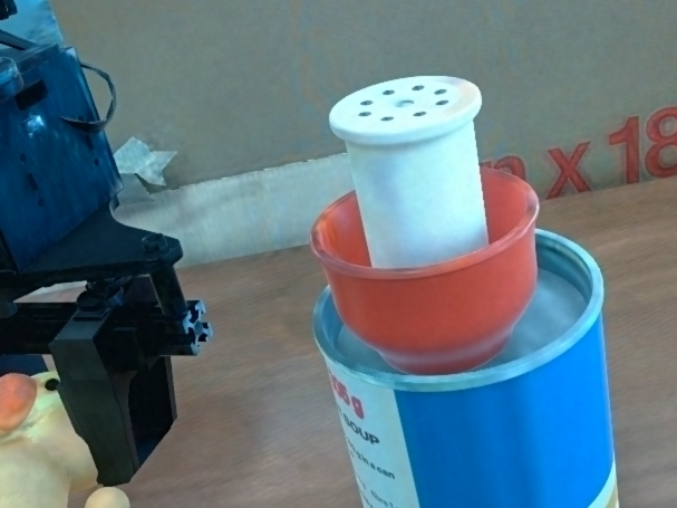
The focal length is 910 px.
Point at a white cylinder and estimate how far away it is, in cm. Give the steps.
Location: (397, 146)
Edges: (354, 183), (477, 159)
Span in the image = √((477 - 354)² + (183 - 159)²) = 125 px
Physical span ≈ 2.4 cm
Distance from the camera = focal length × physical span / span in the image = 910 × 2.4 / 125 = 17.5 cm
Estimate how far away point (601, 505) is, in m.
0.206
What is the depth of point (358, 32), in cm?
37.6
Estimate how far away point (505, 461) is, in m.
0.184
